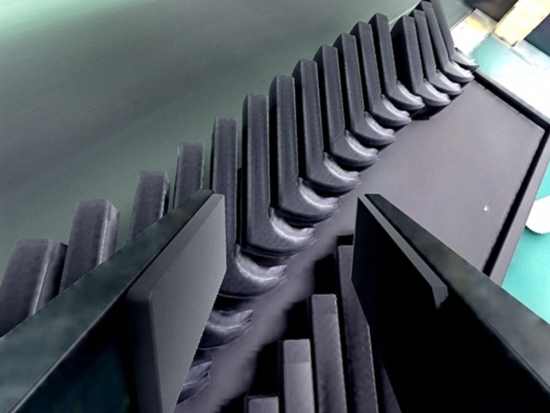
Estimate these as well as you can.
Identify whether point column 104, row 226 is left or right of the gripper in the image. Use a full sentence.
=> Relative to my fingers, point column 104, row 226 is on my left.
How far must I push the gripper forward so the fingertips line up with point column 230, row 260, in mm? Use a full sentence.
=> Point column 230, row 260 lies ahead of the gripper tips, along the gripper axis, by 44mm.
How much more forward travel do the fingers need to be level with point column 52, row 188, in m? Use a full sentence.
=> The axial distance from the jaws to point column 52, row 188 is 0.174m.
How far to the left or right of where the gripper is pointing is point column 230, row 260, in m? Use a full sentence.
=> Taken left-right from the claw, point column 230, row 260 is located 0.027m to the left.
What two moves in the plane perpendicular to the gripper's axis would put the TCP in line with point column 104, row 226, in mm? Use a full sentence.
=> The sideways and vertical offset from the gripper's axis to point column 104, row 226 is 79mm to the left and 15mm down.
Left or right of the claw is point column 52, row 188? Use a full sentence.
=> To center on point column 52, row 188, the arm must translate left.
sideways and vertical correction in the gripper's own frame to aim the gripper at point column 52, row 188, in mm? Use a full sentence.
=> The alignment correction needed for point column 52, row 188 in the gripper's frame is 216mm to the left and 37mm down.
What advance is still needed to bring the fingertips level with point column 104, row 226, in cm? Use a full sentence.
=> Ignoring sideways offset, point column 104, row 226 is ahead of the fingertips along the gripper's axis by 4.0cm.
